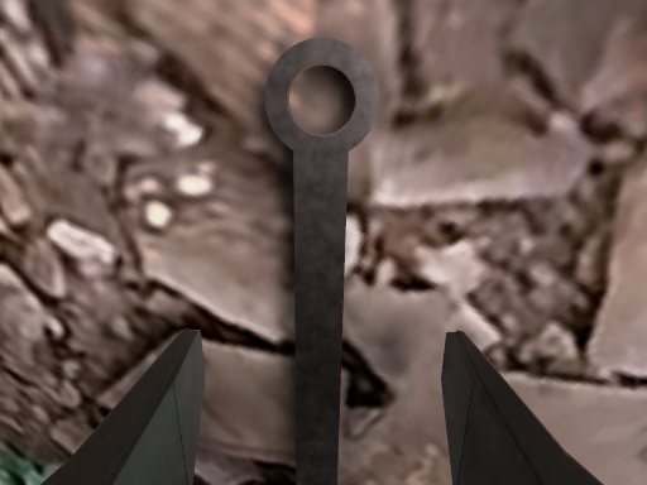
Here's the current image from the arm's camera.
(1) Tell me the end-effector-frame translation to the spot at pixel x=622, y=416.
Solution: 7 cm right, then 2 cm down, then 1 cm forward.
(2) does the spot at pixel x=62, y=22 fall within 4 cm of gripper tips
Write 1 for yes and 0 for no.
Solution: 0
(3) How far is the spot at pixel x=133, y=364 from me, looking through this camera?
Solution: 9 cm.
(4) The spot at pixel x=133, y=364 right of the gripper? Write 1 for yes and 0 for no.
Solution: 0
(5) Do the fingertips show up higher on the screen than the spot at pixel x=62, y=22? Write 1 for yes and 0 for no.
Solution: 0.
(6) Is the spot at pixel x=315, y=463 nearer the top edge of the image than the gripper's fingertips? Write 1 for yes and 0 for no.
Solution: 0.
